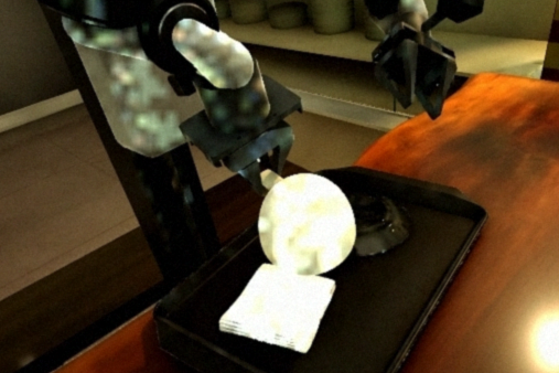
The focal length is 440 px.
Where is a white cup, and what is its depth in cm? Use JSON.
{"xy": [301, 234], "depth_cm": 40.7}
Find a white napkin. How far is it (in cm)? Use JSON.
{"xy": [271, 308], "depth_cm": 52.4}
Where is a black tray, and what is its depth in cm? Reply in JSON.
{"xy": [350, 361], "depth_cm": 47.1}
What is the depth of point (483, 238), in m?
0.611
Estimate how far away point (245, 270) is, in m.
0.603
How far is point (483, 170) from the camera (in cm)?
74.9
